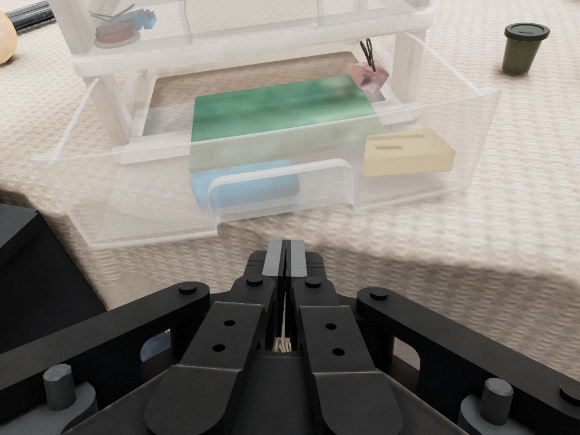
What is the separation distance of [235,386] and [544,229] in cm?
18.5

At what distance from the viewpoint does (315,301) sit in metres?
0.107

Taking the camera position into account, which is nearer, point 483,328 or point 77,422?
point 77,422

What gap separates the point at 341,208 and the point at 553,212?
0.349 feet

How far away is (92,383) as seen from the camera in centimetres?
8.9

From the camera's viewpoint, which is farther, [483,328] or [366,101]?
[366,101]

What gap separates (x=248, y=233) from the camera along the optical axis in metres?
0.220

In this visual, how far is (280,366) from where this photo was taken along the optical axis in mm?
82

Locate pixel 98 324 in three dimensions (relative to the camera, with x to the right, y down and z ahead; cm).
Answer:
(-4.5, 2.5, 9.3)

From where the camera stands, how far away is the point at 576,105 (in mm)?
275

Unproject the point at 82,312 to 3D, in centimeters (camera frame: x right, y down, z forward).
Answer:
(-15.1, 6.9, 28.9)

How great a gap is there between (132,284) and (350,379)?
27.2 cm

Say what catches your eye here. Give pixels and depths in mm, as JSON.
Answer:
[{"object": "pink faceted block", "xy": [370, 82], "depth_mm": 279}, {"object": "tiny toy cup", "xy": [523, 56], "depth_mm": 300}]

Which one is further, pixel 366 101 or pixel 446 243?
pixel 366 101

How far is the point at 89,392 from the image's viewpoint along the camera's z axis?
0.082m

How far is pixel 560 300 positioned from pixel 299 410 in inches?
6.54

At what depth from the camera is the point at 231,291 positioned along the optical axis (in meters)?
0.111

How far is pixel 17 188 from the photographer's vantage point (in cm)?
26.1
